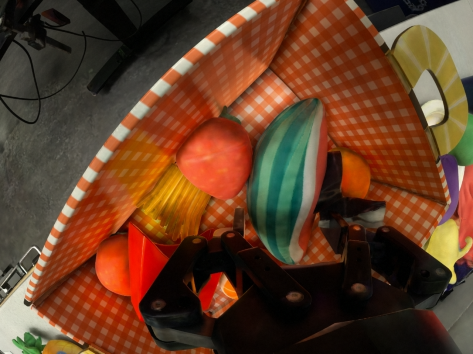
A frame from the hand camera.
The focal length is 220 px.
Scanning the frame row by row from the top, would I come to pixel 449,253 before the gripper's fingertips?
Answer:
no
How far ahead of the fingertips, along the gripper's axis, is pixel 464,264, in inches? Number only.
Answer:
1.6
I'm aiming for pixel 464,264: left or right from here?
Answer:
right
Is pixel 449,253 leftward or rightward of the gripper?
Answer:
right
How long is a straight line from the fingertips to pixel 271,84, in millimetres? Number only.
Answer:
103
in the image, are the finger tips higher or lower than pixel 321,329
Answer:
higher
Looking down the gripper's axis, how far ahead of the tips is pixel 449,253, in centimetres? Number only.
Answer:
1.2
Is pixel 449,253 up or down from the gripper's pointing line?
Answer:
down
